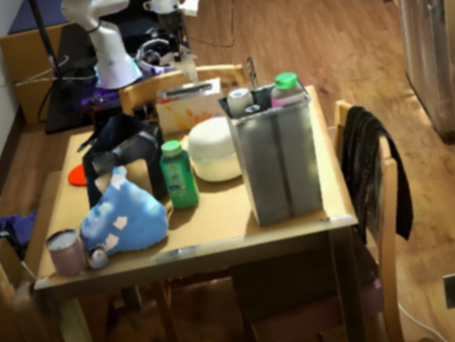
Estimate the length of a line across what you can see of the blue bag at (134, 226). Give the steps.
Actual size ≈ 20.1 cm
Edges: (97, 205), (159, 241)
Apparent size = √((159 − 97)² + (241 − 205)²) = 72 px
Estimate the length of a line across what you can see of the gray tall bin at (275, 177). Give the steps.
Actual size ≈ 37.5 cm
Edges: (261, 87), (299, 215)
Apparent size = √((299 − 261)² + (215 − 87)²) = 134 px
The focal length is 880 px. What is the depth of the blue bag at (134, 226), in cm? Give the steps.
Distance from the camera = focal length × actual size ÷ apparent size = 880 × 20.1 ÷ 72 = 245.7 cm
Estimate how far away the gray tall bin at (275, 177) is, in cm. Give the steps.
Distance from the camera = focal length × actual size ÷ apparent size = 880 × 37.5 ÷ 134 = 246.3 cm
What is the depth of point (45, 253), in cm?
254.0
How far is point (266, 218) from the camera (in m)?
2.457
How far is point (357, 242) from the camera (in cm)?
286.5
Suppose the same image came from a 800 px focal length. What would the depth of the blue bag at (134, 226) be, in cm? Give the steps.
Distance from the camera = focal length × actual size ÷ apparent size = 800 × 20.1 ÷ 72 = 223.3 cm
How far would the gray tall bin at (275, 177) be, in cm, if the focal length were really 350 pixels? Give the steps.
Distance from the camera = focal length × actual size ÷ apparent size = 350 × 37.5 ÷ 134 = 97.9 cm
